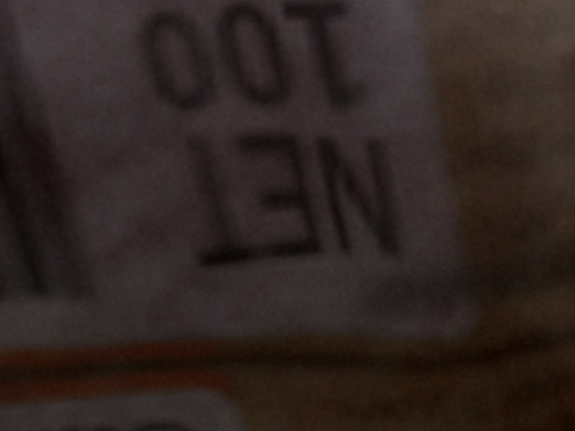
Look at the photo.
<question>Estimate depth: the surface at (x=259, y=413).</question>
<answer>~108 millimetres</answer>
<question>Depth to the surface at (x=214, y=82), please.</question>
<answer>~102 millimetres</answer>
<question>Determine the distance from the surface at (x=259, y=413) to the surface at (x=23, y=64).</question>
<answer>~27 millimetres</answer>
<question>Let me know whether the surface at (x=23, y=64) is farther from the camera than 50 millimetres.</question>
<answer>Yes</answer>
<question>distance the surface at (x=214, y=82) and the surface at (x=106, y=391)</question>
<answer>~21 millimetres</answer>
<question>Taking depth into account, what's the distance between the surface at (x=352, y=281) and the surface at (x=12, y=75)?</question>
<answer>~25 millimetres</answer>
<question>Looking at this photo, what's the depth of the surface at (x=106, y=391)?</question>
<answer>~107 millimetres</answer>
